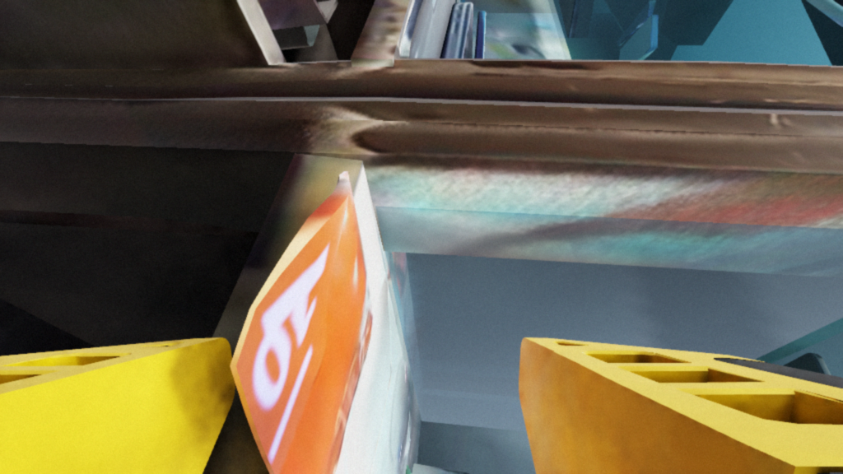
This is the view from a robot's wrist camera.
[request] In the wrist cam, what up/down offset separates the end effector's pointing axis from the point at x=68, y=173?
[A] down 3 centimetres
[B] up 3 centimetres
[reply] B
[request] how much sideways and how much vertical for the gripper to target the point at x=557, y=68
[A] right 7 centimetres; down 8 centimetres
[B] left 7 centimetres; up 8 centimetres
[C] right 7 centimetres; up 8 centimetres
[D] left 7 centimetres; down 8 centimetres
[reply] C
[request] Would the point at x=557, y=68 remain out ahead of the end effector after it moves 30 centimetres forward?
[A] No
[B] Yes
[reply] A
